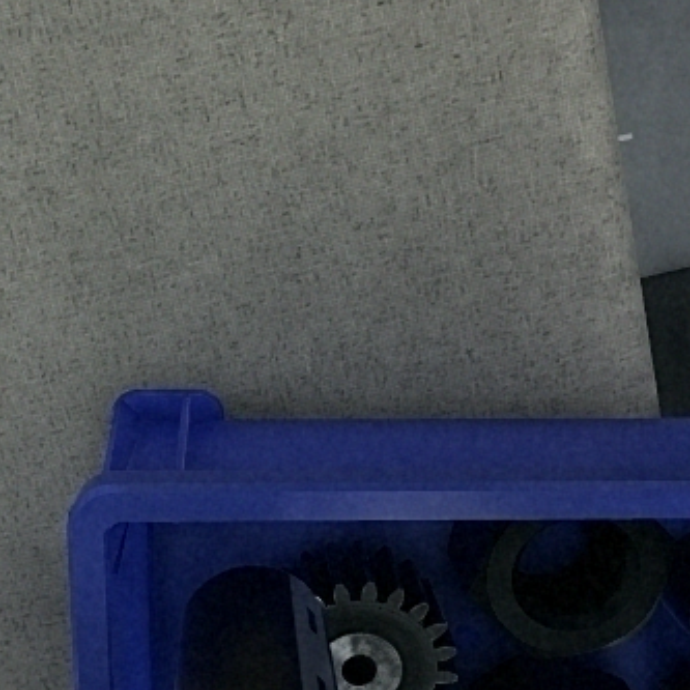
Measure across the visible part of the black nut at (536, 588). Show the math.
Real span ≈ 4.8 cm
Endpoints: (464, 590), (665, 586)
Span in the image = √((665 − 464)² + (590 − 586)²) = 201 px
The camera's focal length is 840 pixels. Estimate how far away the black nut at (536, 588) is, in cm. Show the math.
Distance = focal length × real span ÷ span in the image = 840 × 4.8 ÷ 201 = 20.1 cm
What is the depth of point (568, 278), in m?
0.217
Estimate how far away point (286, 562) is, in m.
0.231
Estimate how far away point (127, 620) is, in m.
0.195
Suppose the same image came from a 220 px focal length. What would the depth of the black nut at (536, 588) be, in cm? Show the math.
Distance = focal length × real span ÷ span in the image = 220 × 4.8 ÷ 201 = 5.3 cm
